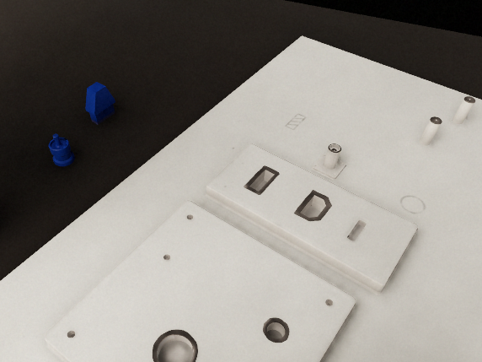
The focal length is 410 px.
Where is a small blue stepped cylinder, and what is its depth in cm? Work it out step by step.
Pixel: (59, 144)
Edges: (53, 134), (67, 166)
Size in pixels = √((67 - 53)² + (166 - 134)²) = 35 px
Actual size ≈ 2.3 cm
Distance from the camera = focal length × actual size / size in pixels = 410 × 2.3 / 35 = 26.9 cm
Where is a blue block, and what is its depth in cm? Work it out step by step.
Pixel: (95, 100)
Edges: (87, 86), (108, 117)
Size in pixels = √((108 - 87)² + (117 - 86)²) = 37 px
Actual size ≈ 2.8 cm
Distance from the camera = focal length × actual size / size in pixels = 410 × 2.8 / 37 = 31.0 cm
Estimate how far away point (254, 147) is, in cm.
27.9
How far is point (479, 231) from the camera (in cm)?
24.6
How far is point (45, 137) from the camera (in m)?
0.307
